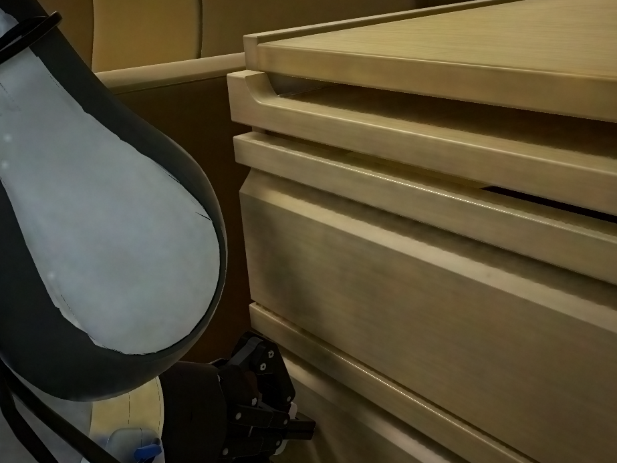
The spot at pixel (268, 274) or the spot at pixel (200, 35), farther from camera? spot at pixel (200, 35)
What is the depth value of the spot at pixel (508, 351)? Report lengths in meters. Leave out the unit. 0.336
How far does the spot at pixel (486, 87) sit from the spot at pixel (450, 379)? Report lengths in meters. Leave out the unit. 0.167
Quick one: depth of the spot at pixel (447, 352)? Report lengths in meters. Leave out the unit. 0.371
